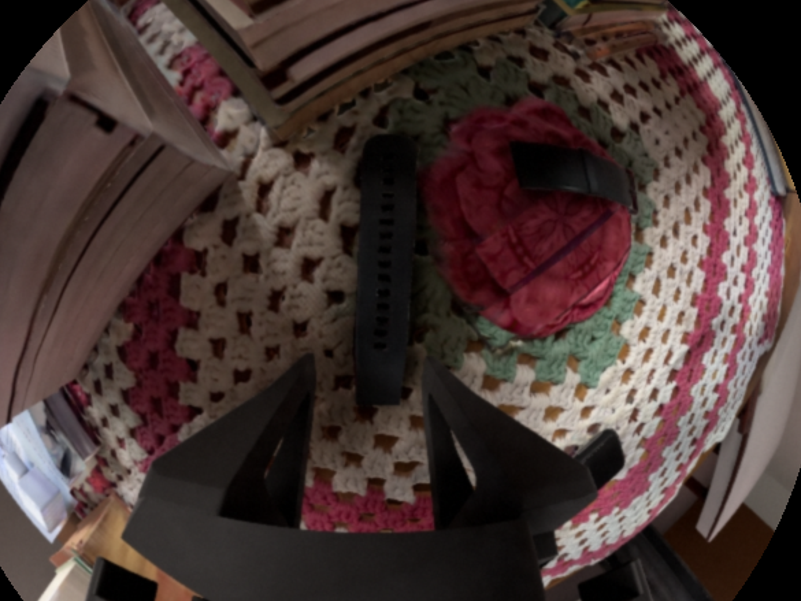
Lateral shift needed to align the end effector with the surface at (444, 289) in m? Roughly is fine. 0.03 m right.
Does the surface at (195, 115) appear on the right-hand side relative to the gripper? No.
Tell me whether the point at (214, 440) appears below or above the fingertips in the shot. Below.
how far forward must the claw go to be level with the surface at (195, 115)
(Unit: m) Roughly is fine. 0.06 m.
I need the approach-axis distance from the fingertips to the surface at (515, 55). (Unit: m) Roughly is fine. 0.07 m.
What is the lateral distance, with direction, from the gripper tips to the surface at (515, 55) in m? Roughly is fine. 0.07 m right.
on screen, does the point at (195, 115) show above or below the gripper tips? Above.
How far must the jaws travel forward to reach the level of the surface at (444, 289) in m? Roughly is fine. 0.02 m.
